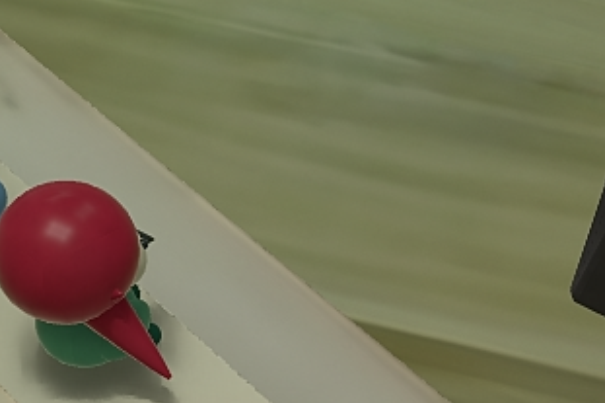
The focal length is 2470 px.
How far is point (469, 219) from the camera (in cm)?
79.7
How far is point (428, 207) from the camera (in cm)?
80.2
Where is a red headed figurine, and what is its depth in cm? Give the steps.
Pixel: (92, 281)
Endpoints: (6, 294), (141, 275)
Size in pixels = sqrt((141 - 6)^2 + (294 - 275)^2) = 136 px
Physical size ≈ 3.3 cm
Depth = focal length * physical size / size in pixels = 2470 * 3.3 / 136 = 59.9 cm
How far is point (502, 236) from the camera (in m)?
0.790
